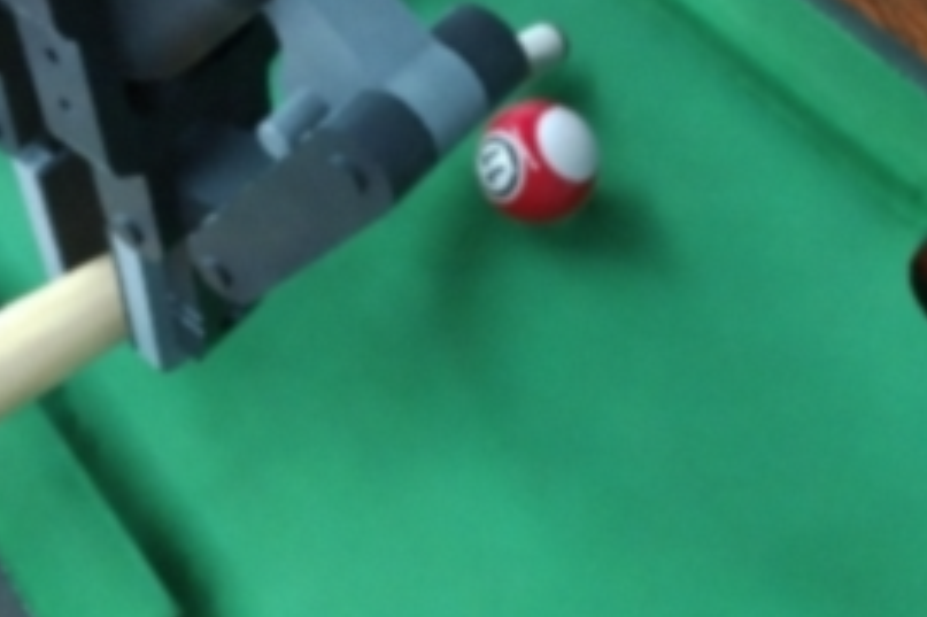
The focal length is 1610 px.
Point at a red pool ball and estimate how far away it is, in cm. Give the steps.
Location: (542, 184)
Endpoints: (537, 99), (537, 223)
Size in pixels = 223 - 99 = 124 px
True size ≈ 2.4 cm
Distance = focal length × true size / size in pixels = 1610 × 2.4 / 124 = 31.2 cm
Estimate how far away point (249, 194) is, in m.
0.19
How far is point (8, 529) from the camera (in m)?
0.25
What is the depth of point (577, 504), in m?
0.28
